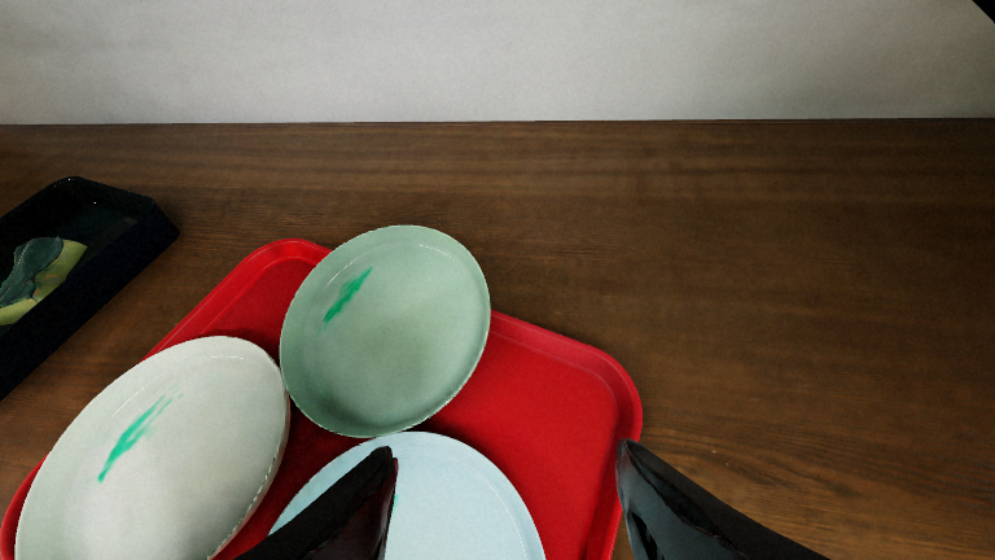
So is pixel (x=612, y=160) closer to the fingertips, or the white plate at (x=143, y=438)? Among pixel (x=612, y=160) and the white plate at (x=143, y=438), the end effector's fingertips are closer to the white plate at (x=143, y=438).
Relative to my gripper, is pixel (x=552, y=357) on the left or the right? Horizontally, pixel (x=552, y=357) is offset from the gripper to the right.
side-to-side offset of pixel (x=267, y=246) from fingertips Taken left-right from the claw, pixel (x=267, y=246) is located 25.0 cm to the left.
how far do the fingers have to go forward to get to pixel (x=267, y=246) The axial distance from the jaws to pixel (x=267, y=246) is 28.8 cm.
Moving forward 27 cm along where it's aimed, does the hand stay short of pixel (x=552, y=357)? no
